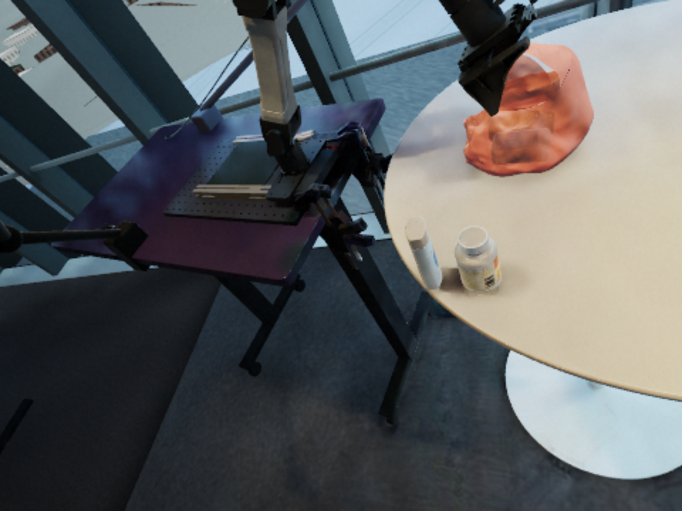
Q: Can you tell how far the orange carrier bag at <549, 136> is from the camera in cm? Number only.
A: 62.1
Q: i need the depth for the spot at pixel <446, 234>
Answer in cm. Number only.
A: 67.3
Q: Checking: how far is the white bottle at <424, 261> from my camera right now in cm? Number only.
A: 56.4
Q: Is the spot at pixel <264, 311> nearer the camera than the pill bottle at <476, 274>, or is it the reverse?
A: pill bottle at <476, 274>
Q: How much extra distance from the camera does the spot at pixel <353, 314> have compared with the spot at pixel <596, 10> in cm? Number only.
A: 62.1
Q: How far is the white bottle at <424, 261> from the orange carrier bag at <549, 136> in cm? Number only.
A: 28.9
